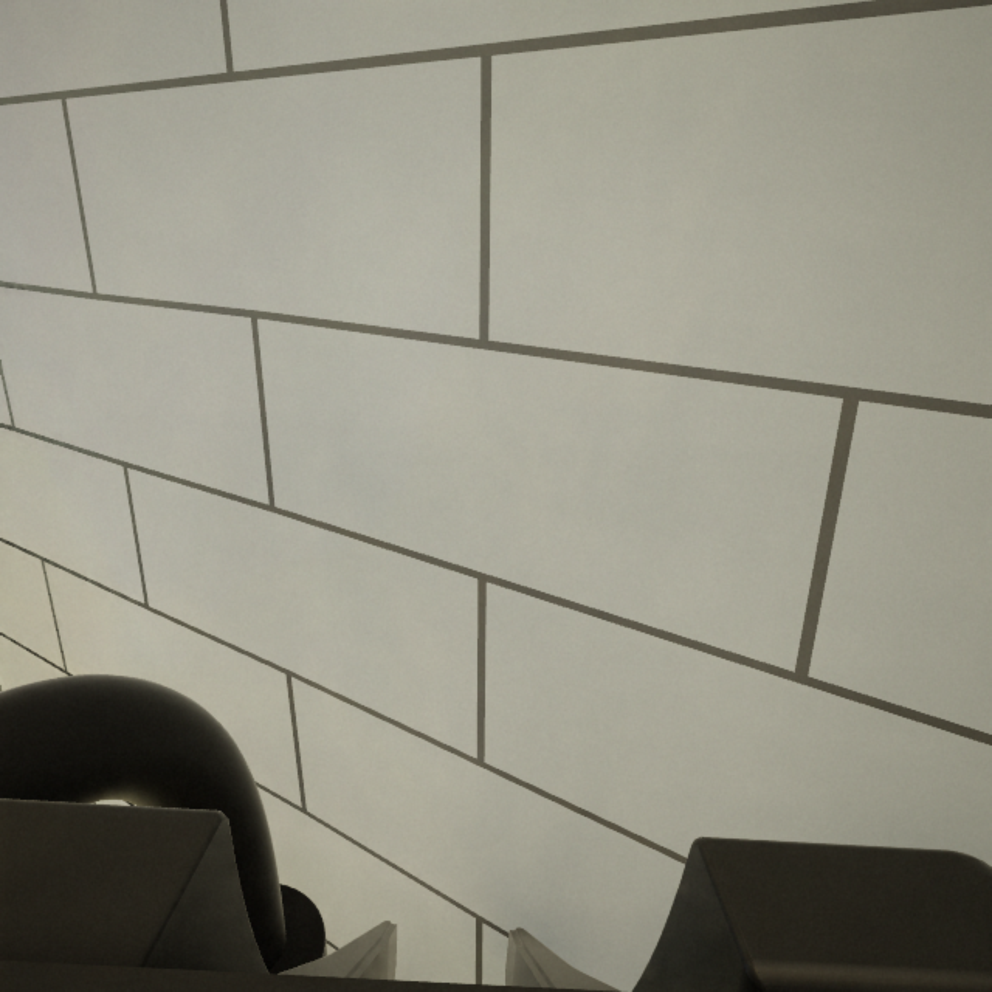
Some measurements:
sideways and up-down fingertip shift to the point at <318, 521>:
25 millimetres left, then 75 millimetres up
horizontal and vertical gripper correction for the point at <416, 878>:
8 millimetres left, then 0 millimetres up
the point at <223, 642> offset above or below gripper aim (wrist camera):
38 millimetres up
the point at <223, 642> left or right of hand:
left
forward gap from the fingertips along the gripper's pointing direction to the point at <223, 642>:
45 millimetres
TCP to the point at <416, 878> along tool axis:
15 millimetres
